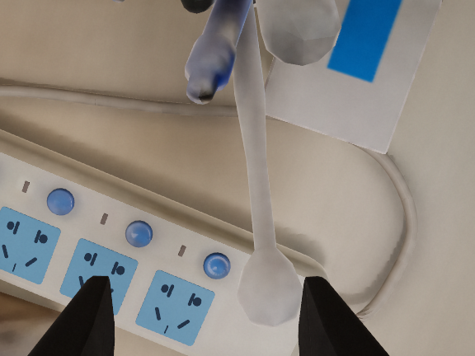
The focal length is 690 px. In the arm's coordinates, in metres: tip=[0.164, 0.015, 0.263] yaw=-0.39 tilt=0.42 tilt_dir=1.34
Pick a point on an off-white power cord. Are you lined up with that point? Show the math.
Off-white power cord: at (2, 88)
Going straight down, the gripper lands at: (236, 108)
Gap right in the picture ~ -0.121 m
Gap up in the picture ~ 0.011 m
Picture right, in the arm's axes = (cos(yaw), sin(yaw)) = (cos(-0.39), sin(-0.39)) = (0.925, -0.380)
Picture up, in the arm's axes = (-sin(yaw), cos(yaw)) = (0.380, 0.925)
Move = gap right * picture right + gap up * picture up = -0.121 * (0.925, -0.380) + 0.011 * (0.380, 0.925) = (-0.108, 0.056) m
Target = tip + move = (0.164, 0.015) + (-0.108, 0.056) = (0.056, 0.071) m
Length of the move = sqrt((-0.108)**2 + 0.056**2) = 0.122 m
Lined up (within 0.02 m)? 0.122 >= 0.02, so no
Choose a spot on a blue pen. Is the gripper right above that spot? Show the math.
Blue pen: at (212, 76)
Going straight down, the gripper lands at: (236, 108)
Gap right in the picture ~ -0.004 m
Gap up in the picture ~ 0.031 m
Picture right, in the arm's axes = (cos(yaw), sin(yaw)) = (cos(-0.39), sin(-0.39)) = (0.925, -0.380)
Picture up, in the arm's axes = (-sin(yaw), cos(yaw)) = (0.380, 0.925)
Move = gap right * picture right + gap up * picture up = -0.004 * (0.925, -0.380) + 0.031 * (0.380, 0.925) = (0.008, 0.030) m
Target = tip + move = (0.164, 0.015) + (0.008, 0.030) = (0.172, 0.045) m
Length of the move = sqrt(0.008**2 + 0.030**2) = 0.031 m
Lined up (within 0.02 m)? 0.031 >= 0.02, so no
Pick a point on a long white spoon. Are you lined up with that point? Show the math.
Long white spoon: at (272, 299)
Going straight down, the gripper lands at: (236, 108)
Gap right in the picture ~ 0.012 m
Gap up in the picture ~ -0.019 m
Picture right, in the arm's axes = (cos(yaw), sin(yaw)) = (cos(-0.39), sin(-0.39)) = (0.925, -0.380)
Picture up, in the arm's axes = (-sin(yaw), cos(yaw)) = (0.380, 0.925)
Move = gap right * picture right + gap up * picture up = 0.012 * (0.925, -0.380) + (-0.019) * (0.380, 0.925) = (0.004, -0.022) m
Target = tip + move = (0.164, 0.015) + (0.004, -0.022) = (0.168, -0.007) m
Length of the move = sqrt(0.004**2 + (-0.022)**2) = 0.022 m
Lined up (within 0.02 m)? 0.022 >= 0.02, so no
